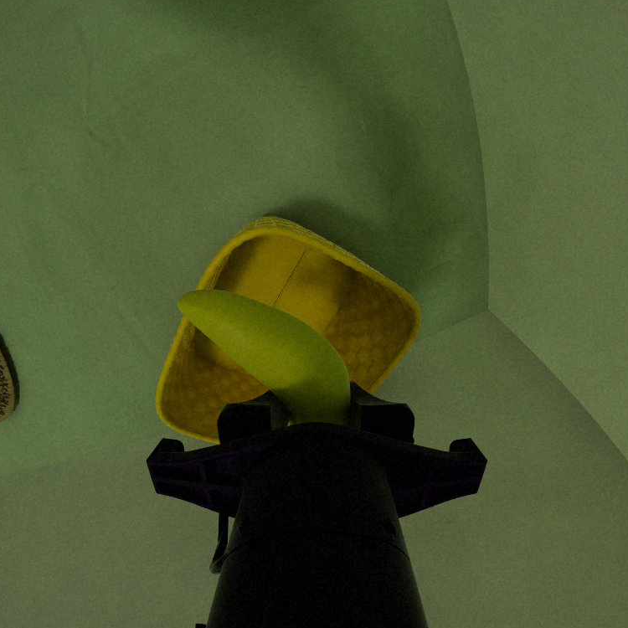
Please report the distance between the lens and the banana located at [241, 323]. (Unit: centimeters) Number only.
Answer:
12.5
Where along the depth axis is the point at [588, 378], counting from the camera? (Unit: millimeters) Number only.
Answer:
237
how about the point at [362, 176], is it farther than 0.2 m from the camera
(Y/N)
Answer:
Y
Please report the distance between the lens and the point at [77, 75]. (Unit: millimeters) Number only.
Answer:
171
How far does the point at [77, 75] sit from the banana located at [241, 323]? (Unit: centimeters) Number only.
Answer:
27.9
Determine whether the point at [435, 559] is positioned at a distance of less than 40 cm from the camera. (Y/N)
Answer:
Y
